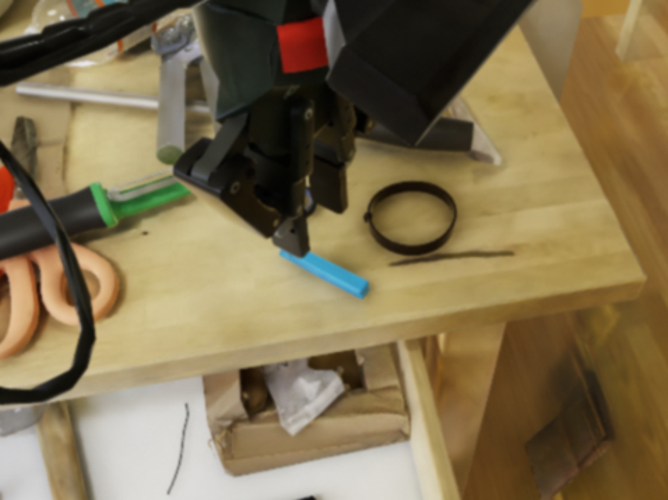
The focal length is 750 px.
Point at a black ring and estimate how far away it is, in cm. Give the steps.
Location: (382, 196)
Edges: (363, 218), (456, 218)
Apparent size = 456 − 363 = 93 px
Actual size ≈ 6.1 cm
Depth = focal length × actual size ÷ apparent size = 750 × 6.1 ÷ 93 = 49.2 cm
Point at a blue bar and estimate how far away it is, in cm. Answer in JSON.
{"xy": [361, 285], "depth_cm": 45.4}
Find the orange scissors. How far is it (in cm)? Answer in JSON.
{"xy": [24, 295], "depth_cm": 43.7}
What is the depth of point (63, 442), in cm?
57.5
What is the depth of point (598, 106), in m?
1.93
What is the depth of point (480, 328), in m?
0.53
